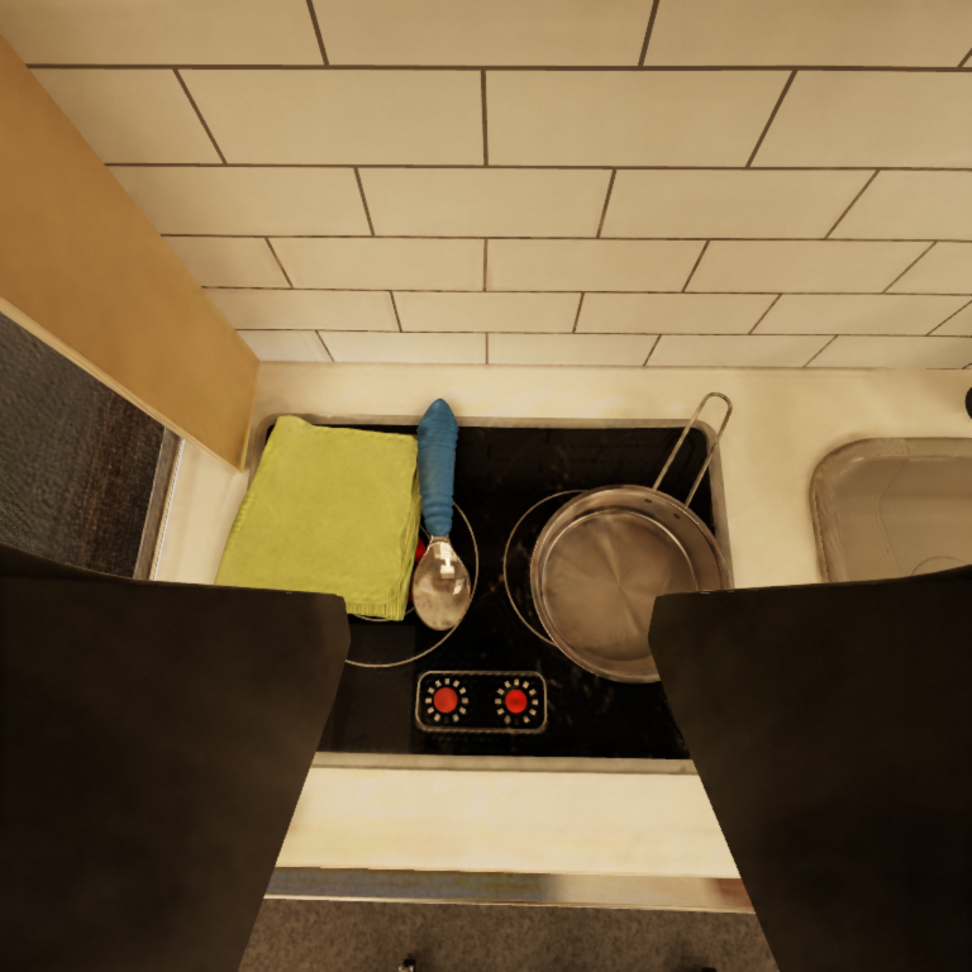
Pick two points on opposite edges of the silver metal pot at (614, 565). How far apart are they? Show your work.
Actual span ≈ 13.2 cm
Opposite edges: (564, 654), (716, 449)
Span in pixels = √((716 − 564)² + (654 − 449)²) = 255 px
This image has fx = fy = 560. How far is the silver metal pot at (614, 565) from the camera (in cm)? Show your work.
Distance from the camera = focal length × actual span / span in pixels = 560 × 13.2 / 255 = 29.0 cm
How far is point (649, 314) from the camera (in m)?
0.294
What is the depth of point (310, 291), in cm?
28.1
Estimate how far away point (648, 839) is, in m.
0.269
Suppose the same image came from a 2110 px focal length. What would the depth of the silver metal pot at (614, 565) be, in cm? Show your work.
Distance from the camera = focal length × actual span / span in pixels = 2110 × 13.2 / 255 = 109.2 cm
